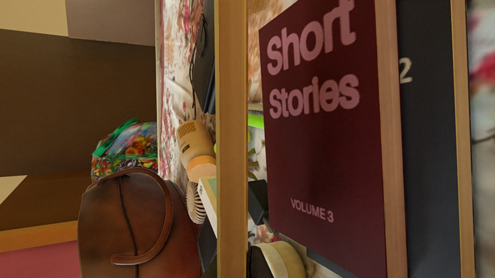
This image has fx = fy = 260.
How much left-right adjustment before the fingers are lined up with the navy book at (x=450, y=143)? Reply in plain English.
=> Roughly 100 millimetres to the right.
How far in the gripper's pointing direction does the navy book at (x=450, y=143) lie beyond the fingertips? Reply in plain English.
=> 45 millimetres more.
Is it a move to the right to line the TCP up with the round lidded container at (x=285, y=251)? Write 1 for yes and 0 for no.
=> 1
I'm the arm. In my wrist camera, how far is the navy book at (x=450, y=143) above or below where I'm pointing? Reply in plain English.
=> 28 millimetres up relative to the gripper axis.
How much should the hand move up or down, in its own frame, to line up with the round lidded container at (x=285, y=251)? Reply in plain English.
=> It's 118 millimetres down.
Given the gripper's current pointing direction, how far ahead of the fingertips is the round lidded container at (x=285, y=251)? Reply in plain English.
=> 127 millimetres more.
